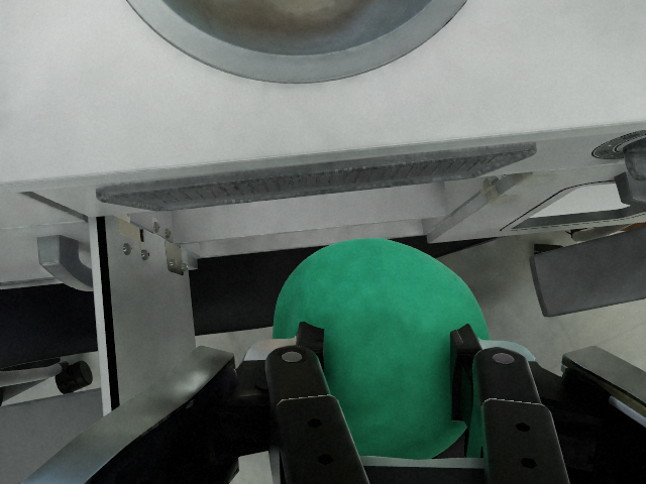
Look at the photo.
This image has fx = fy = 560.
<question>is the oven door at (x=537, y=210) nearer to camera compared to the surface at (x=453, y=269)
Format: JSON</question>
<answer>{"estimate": true}</answer>
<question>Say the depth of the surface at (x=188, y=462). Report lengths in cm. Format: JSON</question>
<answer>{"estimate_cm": 11.2}</answer>
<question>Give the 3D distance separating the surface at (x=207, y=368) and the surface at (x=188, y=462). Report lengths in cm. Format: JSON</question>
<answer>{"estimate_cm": 1.9}</answer>
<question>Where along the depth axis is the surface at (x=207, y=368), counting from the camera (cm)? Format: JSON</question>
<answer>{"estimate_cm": 11.6}</answer>
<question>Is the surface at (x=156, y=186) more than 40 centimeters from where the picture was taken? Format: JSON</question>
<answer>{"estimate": false}</answer>
